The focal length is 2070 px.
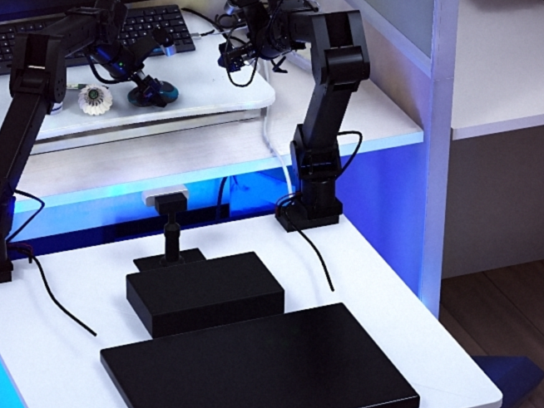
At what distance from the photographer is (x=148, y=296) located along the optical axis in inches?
132.41

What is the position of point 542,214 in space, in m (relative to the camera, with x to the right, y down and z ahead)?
(0.656, 0.026, 5.009)

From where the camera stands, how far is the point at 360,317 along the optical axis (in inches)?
134.28

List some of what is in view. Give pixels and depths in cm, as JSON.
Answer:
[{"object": "white badminton shuttlecock", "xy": [96, 94], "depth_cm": 398.9}]

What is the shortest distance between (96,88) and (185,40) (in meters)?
0.314

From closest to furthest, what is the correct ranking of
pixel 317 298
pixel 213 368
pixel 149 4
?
pixel 213 368 → pixel 317 298 → pixel 149 4

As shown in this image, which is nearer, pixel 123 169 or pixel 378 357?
pixel 378 357

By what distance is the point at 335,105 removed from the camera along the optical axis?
3.500 metres

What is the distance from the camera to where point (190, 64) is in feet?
13.634

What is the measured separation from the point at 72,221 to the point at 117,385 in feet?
4.479

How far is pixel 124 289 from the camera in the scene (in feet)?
11.404

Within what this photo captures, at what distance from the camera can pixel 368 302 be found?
11.322ft

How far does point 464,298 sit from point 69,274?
5.381 ft

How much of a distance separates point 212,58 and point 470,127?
1.788 ft

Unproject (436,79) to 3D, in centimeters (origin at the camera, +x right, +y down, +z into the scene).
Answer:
(31.4, -23.8, 395.3)

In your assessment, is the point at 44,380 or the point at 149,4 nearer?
the point at 44,380

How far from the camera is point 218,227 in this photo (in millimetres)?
3671

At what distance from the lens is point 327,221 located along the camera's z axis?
3.679m
